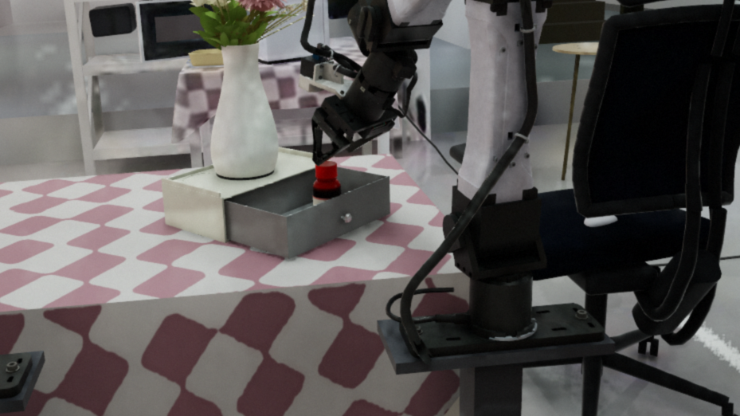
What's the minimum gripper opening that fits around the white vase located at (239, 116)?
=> About 8.5 cm
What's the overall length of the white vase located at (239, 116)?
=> About 20.5 cm
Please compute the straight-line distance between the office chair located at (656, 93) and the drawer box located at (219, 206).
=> About 102.9 cm
